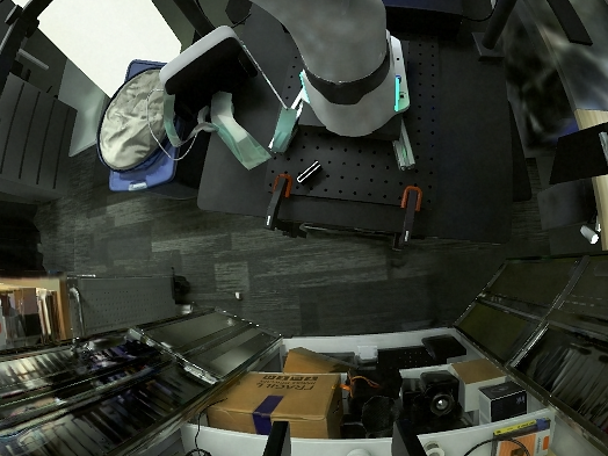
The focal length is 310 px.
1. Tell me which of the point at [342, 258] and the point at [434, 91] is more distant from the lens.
point at [342, 258]
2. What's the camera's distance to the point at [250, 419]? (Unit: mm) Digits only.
695
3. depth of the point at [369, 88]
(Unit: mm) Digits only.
359
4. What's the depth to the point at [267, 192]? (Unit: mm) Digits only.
562
